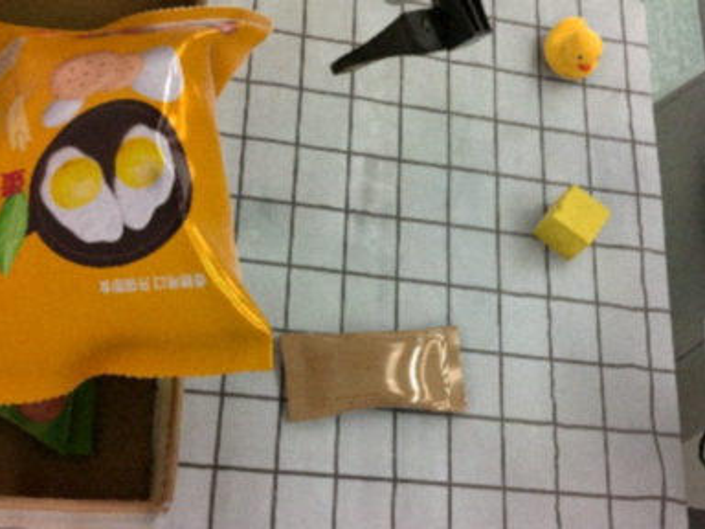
The z-distance from the camera to the yellow rubber duck at (575, 52) is 761 millimeters.
The actual distance between the yellow block at (584, 212) and the yellow rubber duck at (575, 52) is close to 139 millimeters.
The real-world distance between the brown packet at (325, 384) and point (96, 50) is approximately 272 millimeters.
In this image, the depth of the yellow block at (584, 212) is roughly 709 millimeters.
In this image, the depth of point (167, 4) is roughly 579 millimeters.
